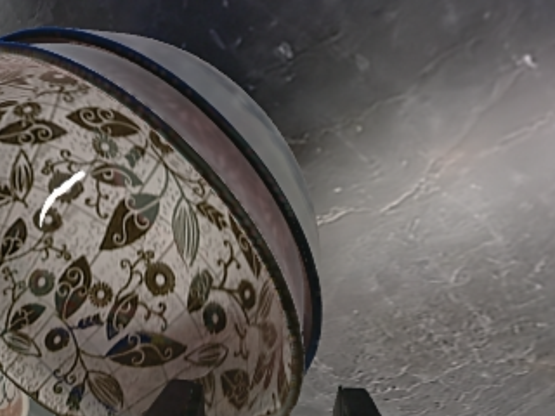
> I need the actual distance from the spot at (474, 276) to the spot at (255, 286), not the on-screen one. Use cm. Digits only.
7.1
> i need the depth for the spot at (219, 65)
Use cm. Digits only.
15.7
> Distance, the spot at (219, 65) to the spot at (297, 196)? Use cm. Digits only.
6.6
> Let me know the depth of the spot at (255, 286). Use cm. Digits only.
14.7
